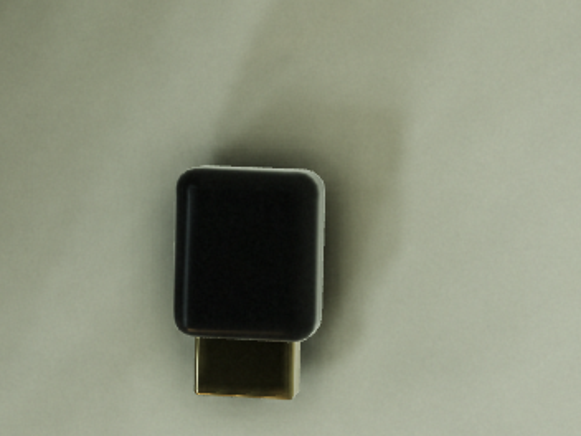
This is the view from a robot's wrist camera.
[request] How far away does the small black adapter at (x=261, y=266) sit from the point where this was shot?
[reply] 15.9 cm
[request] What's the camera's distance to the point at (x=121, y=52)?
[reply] 17.0 cm
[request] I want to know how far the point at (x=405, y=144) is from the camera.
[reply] 16.4 cm
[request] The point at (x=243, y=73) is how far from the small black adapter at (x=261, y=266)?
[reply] 2.4 cm
